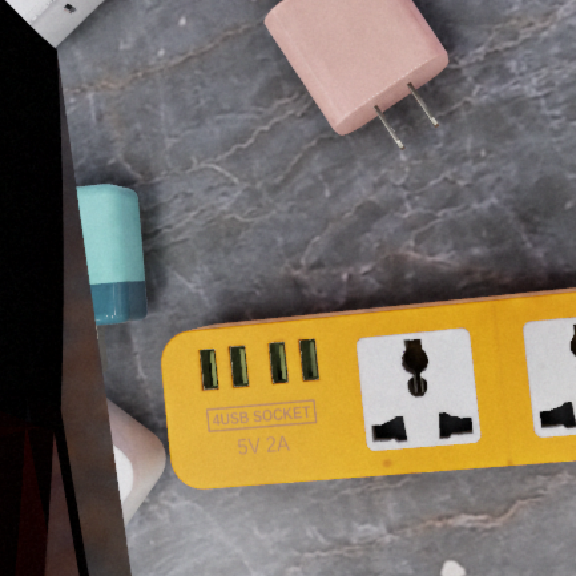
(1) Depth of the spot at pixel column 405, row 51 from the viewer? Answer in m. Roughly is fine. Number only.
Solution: 0.29
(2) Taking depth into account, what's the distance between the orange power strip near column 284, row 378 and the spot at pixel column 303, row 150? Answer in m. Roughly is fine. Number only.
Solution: 0.08
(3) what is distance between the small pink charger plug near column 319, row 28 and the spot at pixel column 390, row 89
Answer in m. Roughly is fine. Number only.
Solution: 0.03
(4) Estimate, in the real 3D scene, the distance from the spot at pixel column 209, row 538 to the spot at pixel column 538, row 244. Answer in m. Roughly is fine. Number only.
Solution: 0.15
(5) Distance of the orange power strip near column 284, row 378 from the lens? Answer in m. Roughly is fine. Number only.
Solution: 0.30
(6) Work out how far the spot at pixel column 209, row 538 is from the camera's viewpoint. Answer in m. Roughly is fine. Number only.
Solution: 0.34
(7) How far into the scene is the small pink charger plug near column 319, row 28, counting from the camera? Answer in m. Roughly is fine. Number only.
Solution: 0.30
